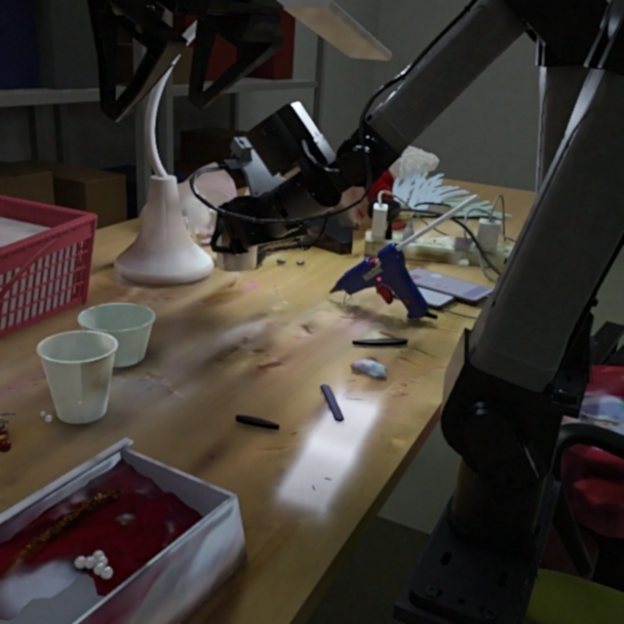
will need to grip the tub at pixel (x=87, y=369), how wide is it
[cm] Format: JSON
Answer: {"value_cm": 6.2}
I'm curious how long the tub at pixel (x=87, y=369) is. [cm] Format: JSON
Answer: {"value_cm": 9.1}
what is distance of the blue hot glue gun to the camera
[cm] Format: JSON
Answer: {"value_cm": 95.6}
